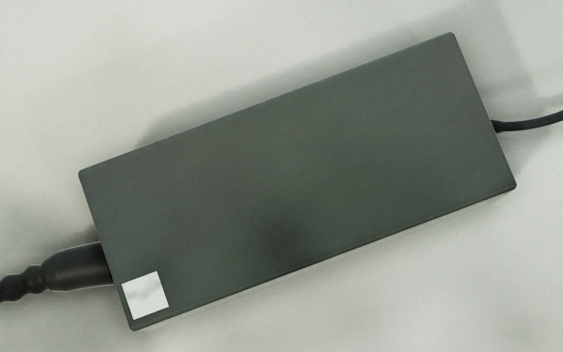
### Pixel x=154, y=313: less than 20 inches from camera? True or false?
true

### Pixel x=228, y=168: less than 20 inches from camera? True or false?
true

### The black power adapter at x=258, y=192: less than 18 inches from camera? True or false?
true

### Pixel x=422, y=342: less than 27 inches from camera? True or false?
true

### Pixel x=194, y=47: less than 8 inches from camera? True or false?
false

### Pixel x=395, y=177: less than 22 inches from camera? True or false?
true

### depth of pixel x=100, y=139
11.2 inches

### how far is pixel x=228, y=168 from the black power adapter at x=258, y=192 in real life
0.4 inches

